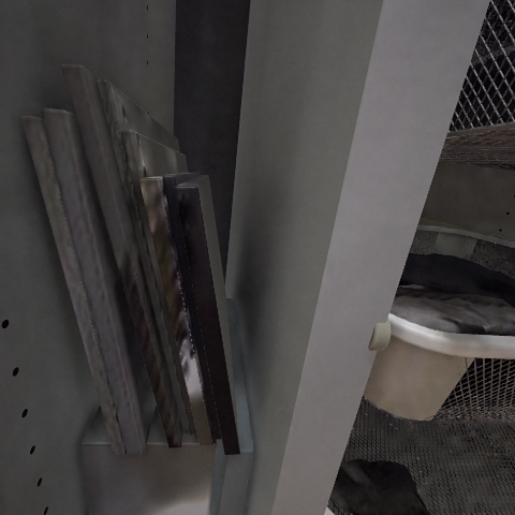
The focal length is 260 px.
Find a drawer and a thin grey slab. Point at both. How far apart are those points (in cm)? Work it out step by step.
Drawer: at (402, 367), depth ≈ 16.2 cm
Thin grey slab: at (100, 158), depth ≈ 15.2 cm
Gap across the image ≈ 22.5 cm
Depth gap = 16.2 - 15.2 = 1.0 cm
Distance = √(gap across the image² + depth gap²) = √(22.5² + 1.0²) = 22.5 cm
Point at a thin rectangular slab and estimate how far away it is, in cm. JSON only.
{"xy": [121, 109], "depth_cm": 17.0}
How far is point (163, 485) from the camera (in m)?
0.255
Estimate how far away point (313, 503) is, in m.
0.177
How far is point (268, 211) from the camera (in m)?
0.247
